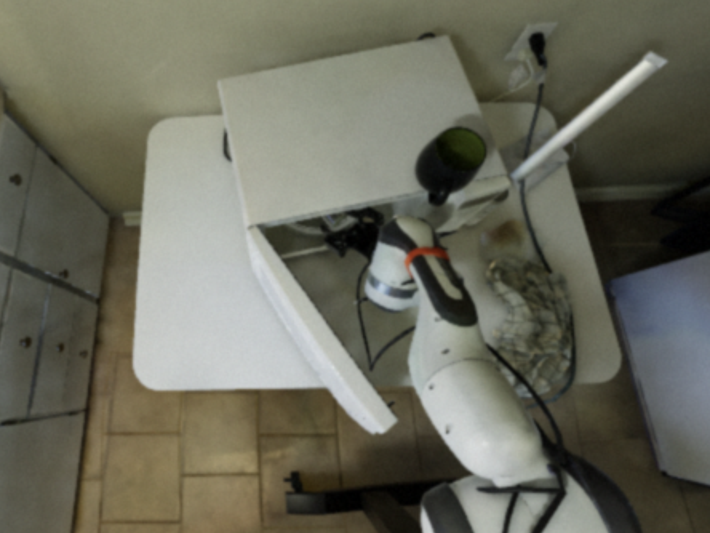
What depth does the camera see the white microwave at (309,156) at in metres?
0.806
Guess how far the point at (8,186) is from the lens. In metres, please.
0.911
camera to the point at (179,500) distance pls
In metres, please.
1.474
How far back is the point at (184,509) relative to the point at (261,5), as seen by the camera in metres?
0.642
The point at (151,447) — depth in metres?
1.491
